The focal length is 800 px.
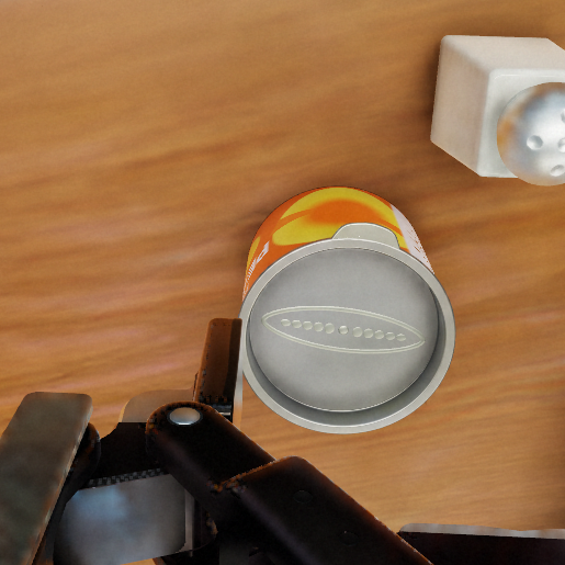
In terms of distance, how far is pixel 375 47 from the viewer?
262mm

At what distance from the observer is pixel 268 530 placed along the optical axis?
0.093m

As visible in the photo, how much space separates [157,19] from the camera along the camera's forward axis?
0.258m

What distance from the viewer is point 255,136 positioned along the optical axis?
0.273 m

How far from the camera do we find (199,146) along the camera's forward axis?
274mm

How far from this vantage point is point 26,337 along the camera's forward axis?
0.303 meters

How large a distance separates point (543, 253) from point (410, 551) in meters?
0.219

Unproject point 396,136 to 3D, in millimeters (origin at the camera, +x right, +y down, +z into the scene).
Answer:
(39, -50, 273)

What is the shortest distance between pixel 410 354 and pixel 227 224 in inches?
3.23

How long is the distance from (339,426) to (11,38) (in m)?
0.166

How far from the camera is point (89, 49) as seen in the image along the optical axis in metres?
0.262

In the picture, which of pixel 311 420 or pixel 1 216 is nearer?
pixel 311 420

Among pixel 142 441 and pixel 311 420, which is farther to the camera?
pixel 311 420

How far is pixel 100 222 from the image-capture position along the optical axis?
0.935ft

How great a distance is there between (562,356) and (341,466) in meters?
0.097

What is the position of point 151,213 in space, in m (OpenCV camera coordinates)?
(-0.047, -0.025, 0.284)
